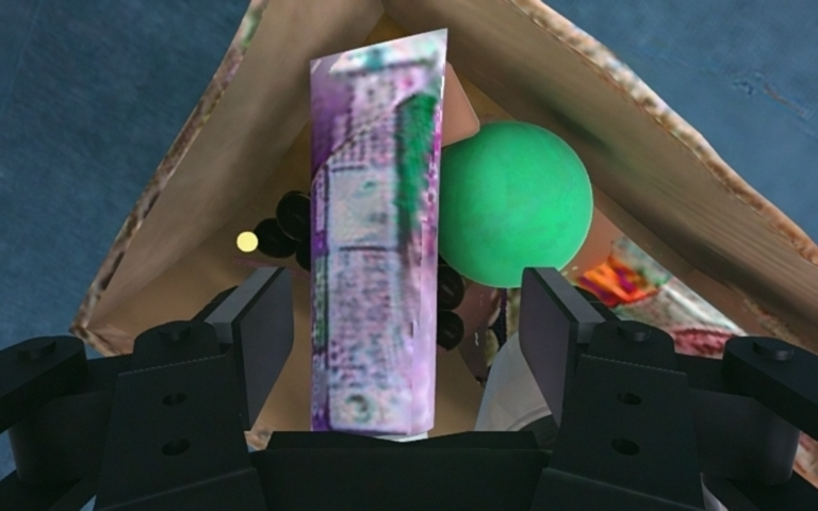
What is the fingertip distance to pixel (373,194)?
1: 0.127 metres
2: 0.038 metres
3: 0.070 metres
2
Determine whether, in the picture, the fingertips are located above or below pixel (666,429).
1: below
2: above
2
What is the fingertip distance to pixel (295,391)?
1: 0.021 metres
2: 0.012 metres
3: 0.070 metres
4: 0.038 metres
3
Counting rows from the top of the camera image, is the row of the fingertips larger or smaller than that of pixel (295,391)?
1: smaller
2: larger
1
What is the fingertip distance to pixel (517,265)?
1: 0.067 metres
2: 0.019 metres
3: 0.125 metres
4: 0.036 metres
1
